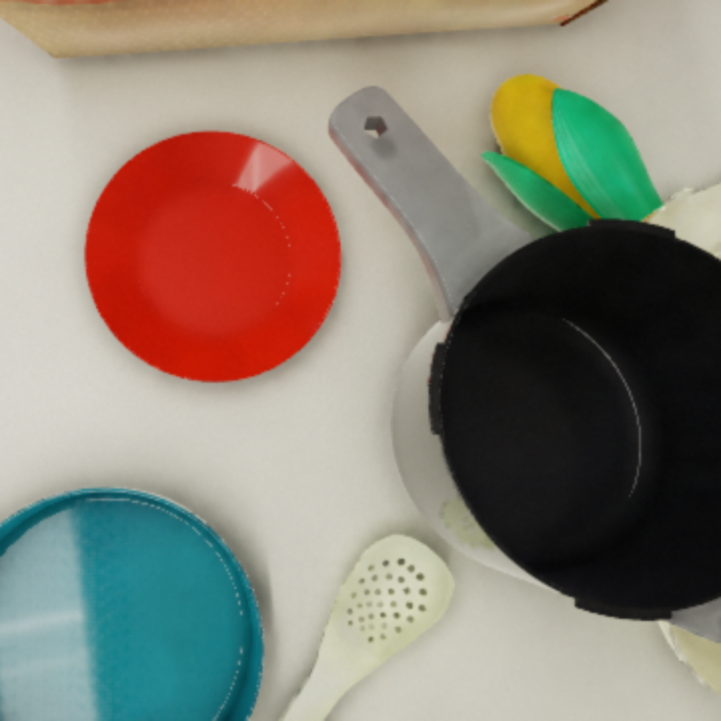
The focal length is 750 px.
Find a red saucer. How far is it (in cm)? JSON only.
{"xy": [231, 291], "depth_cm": 29.9}
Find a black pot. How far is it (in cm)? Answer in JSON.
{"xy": [567, 371], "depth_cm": 30.4}
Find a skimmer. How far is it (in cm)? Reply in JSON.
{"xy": [339, 659], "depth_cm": 28.5}
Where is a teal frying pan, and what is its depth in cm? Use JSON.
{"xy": [25, 637], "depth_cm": 28.0}
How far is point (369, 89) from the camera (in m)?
0.241
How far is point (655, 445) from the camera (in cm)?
29.5
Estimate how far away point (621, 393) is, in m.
0.303
